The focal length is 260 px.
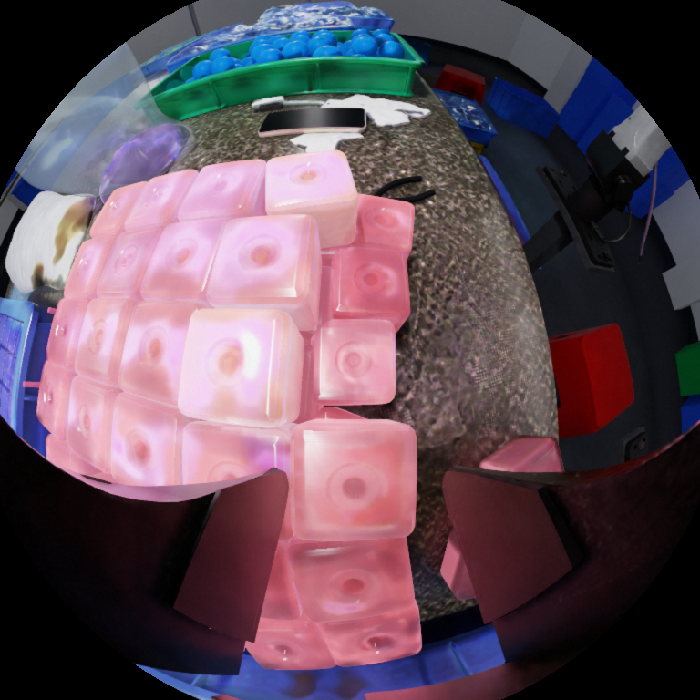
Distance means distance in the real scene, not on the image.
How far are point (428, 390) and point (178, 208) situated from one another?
0.805 ft

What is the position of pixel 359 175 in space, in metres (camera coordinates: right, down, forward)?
(0.012, -0.212, 0.270)

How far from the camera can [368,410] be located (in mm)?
214

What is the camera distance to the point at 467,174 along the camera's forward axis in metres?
0.280

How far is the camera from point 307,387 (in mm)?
163

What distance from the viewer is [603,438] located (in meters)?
0.890

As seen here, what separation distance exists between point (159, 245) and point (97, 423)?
116 mm

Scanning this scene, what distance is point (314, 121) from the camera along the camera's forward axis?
11.18 inches

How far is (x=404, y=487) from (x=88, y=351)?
202mm

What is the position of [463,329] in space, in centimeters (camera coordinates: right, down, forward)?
(10.7, -1.9, 23.1)

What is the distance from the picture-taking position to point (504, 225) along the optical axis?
26.2 centimetres

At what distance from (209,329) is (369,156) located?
0.310 m

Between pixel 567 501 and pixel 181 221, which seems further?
pixel 181 221

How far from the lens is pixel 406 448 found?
0.347 ft

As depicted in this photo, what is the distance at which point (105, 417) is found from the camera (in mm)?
103

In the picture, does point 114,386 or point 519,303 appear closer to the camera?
point 114,386

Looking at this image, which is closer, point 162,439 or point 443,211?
point 162,439

